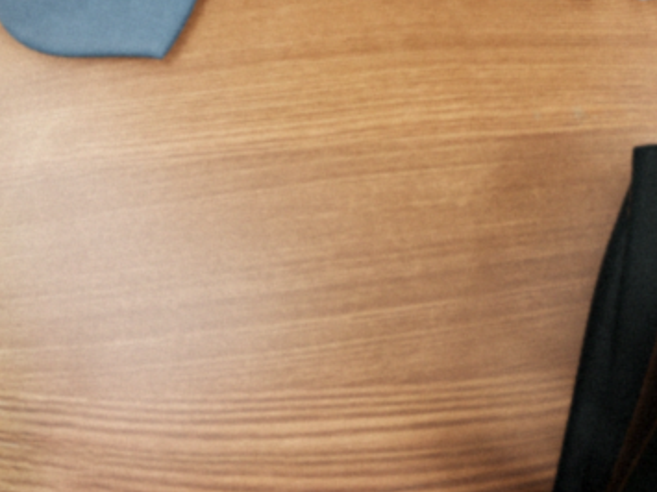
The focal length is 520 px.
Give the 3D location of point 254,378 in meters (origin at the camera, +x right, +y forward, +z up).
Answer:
(-0.034, 0.241, -0.063)

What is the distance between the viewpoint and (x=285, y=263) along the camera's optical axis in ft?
0.815

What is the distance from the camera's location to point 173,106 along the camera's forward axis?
25.8 cm

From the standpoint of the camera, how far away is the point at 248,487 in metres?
0.234

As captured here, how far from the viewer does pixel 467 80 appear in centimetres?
26.2

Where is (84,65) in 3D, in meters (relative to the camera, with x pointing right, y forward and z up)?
(-0.138, 0.261, 0.101)

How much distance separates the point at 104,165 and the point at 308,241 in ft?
0.374

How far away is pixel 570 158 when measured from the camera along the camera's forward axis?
0.844 feet

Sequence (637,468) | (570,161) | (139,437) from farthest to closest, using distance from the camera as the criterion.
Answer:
1. (570,161)
2. (139,437)
3. (637,468)

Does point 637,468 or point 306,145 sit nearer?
point 637,468

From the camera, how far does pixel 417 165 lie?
0.255 m

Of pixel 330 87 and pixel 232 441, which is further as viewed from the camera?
pixel 330 87

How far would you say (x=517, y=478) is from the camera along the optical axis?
0.774 feet

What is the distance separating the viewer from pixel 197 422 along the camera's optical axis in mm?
238

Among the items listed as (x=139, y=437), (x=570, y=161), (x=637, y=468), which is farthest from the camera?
(x=570, y=161)

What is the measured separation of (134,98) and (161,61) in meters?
0.026

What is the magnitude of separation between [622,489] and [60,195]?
0.966ft

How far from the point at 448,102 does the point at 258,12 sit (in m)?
0.115

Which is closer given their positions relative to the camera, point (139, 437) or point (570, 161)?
point (139, 437)

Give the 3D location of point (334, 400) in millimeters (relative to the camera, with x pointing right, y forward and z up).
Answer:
(3, 240, -73)

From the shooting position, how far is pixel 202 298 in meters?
0.246

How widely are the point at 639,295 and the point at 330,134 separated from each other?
17.3 cm

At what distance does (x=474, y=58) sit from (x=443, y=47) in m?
0.018
